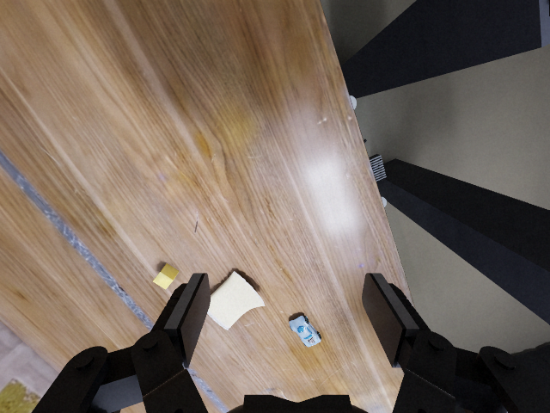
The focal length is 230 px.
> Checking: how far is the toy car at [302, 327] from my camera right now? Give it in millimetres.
410 mm.
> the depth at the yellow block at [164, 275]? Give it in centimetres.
36.9 cm.
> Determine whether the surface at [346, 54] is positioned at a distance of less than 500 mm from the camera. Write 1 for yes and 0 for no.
0
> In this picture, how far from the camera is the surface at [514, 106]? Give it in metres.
1.076 m.
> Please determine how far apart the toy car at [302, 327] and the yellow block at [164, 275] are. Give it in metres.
0.253 m.
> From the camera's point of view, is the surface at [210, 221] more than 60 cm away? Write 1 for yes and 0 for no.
0
